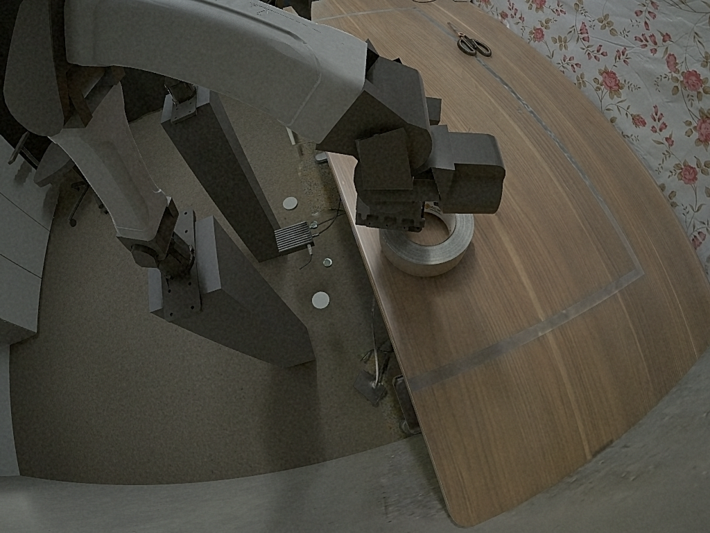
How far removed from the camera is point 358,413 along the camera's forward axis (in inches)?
45.25

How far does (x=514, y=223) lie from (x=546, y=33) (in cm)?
72.2

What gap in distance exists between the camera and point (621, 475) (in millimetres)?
227

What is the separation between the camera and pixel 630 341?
373mm

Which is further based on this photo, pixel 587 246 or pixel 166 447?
pixel 166 447

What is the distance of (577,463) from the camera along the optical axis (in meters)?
0.312

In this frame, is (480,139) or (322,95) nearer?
(322,95)

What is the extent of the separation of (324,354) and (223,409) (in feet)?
1.648

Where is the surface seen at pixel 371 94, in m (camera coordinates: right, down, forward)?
(0.009, -0.091, 0.151)

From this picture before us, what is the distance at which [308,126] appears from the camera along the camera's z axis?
0.174 meters

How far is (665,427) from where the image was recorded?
245mm

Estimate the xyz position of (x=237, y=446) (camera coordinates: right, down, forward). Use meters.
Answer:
(-0.486, 0.744, 1.104)

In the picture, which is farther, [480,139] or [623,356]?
[623,356]

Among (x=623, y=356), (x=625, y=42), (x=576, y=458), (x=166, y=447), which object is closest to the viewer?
(x=576, y=458)

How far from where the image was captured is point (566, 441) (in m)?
0.329

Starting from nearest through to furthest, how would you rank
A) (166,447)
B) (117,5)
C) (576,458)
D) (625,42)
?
(117,5), (576,458), (625,42), (166,447)

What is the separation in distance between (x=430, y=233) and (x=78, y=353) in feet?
6.407

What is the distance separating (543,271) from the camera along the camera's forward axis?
17.01 inches

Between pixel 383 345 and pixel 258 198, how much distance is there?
0.746 m

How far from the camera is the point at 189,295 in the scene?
440 mm

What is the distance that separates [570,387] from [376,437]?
92.3cm

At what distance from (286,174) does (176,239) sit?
1296 millimetres

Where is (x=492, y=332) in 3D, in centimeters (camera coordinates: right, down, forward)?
(18.9, 9.0, 40.2)
